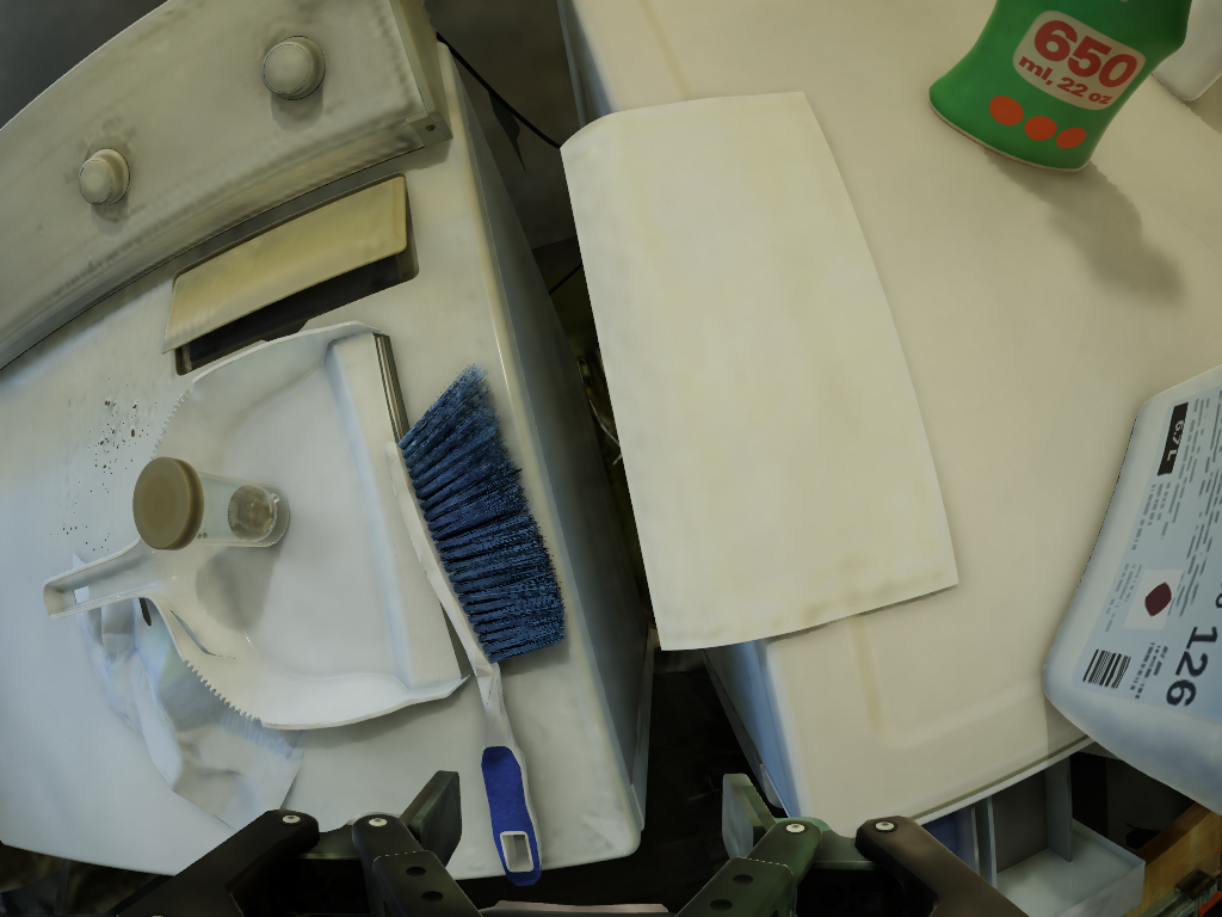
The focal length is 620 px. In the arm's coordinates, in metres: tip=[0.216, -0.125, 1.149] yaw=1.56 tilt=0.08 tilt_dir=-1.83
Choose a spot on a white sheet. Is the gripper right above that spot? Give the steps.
White sheet: pixel (821, 401)
Where the gripper would land: (651, 589)
Gap right in the picture ~ 0.097 m
Gap up in the picture ~ 0.141 m
Picture right, in the arm's axes = (cos(yaw), sin(yaw)) = (cos(1.56), sin(1.56)) = (0.011, 1.000)
Picture up, in the arm's axes = (-sin(yaw), cos(yaw)) = (-1.000, 0.011)
Move = gap right * picture right + gap up * picture up = 0.097 * (0.011, 1.000) + 0.141 * (-1.000, 0.011) = (-0.140, 0.099) m
Goal = tip + move = (0.216, -0.125) + (-0.140, 0.099) = (0.076, -0.026) m
Distance to move = sqrt((-0.140)**2 + 0.099**2) = 0.171 m
Lined up (within 0.02 m)? 0.171 >= 0.02, so no
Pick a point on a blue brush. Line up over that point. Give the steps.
Blue brush: pixel (420, 486)
Where the gripper would land: (651, 589)
Gap right in the picture ~ -0.116 m
Gap up in the picture ~ 0.110 m
Picture right, in the arm's axes = (cos(yaw), sin(yaw)) = (cos(1.56), sin(1.56)) = (0.011, 1.000)
Picture up, in the arm's axes = (-sin(yaw), cos(yaw)) = (-1.000, 0.011)
Move = gap right * picture right + gap up * picture up = -0.116 * (0.011, 1.000) + 0.110 * (-1.000, 0.011) = (-0.111, -0.115) m
Goal = tip + move = (0.216, -0.125) + (-0.111, -0.115) = (0.105, -0.240) m
Distance to move = sqrt((-0.111)**2 + (-0.115)**2) = 0.160 m
Lined up to begin with (within 0.02 m)? 0.160 >= 0.02, so no
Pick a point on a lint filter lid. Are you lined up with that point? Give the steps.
Lint filter lid: pixel (253, 263)
Where the gripper would land: (651, 589)
Gap right in the picture ~ -0.277 m
Gap up in the picture ~ 0.280 m
Picture right, in the arm's axes = (cos(yaw), sin(yaw)) = (cos(1.56), sin(1.56)) = (0.011, 1.000)
Picture up, in the arm's axes = (-sin(yaw), cos(yaw)) = (-1.000, 0.011)
Move = gap right * picture right + gap up * picture up = -0.277 * (0.011, 1.000) + 0.280 * (-1.000, 0.011) = (-0.283, -0.274) m
Goal = tip + move = (0.216, -0.125) + (-0.283, -0.274) = (-0.067, -0.399) m
Distance to move = sqrt((-0.283)**2 + (-0.274)**2) = 0.394 m
Lined up (within 0.02 m)? 0.394 >= 0.02, so no
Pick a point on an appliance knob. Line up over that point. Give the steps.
Appliance knob: pixel (285, 75)
Where the gripper would land: (651, 589)
Gap right in the picture ~ -0.216 m
Gap up in the picture ~ 0.373 m
Picture right, in the arm's axes = (cos(yaw), sin(yaw)) = (cos(1.56), sin(1.56)) = (0.011, 1.000)
Picture up, in the arm's axes = (-sin(yaw), cos(yaw)) = (-1.000, 0.011)
Move = gap right * picture right + gap up * picture up = -0.216 * (0.011, 1.000) + 0.373 * (-1.000, 0.011) = (-0.375, -0.212) m
Goal = tip + move = (0.216, -0.125) + (-0.375, -0.212) = (-0.159, -0.337) m
Distance to move = sqrt((-0.375)**2 + (-0.212)**2) = 0.431 m
Lined up to begin with (within 0.02 m)? 0.431 >= 0.02, so no
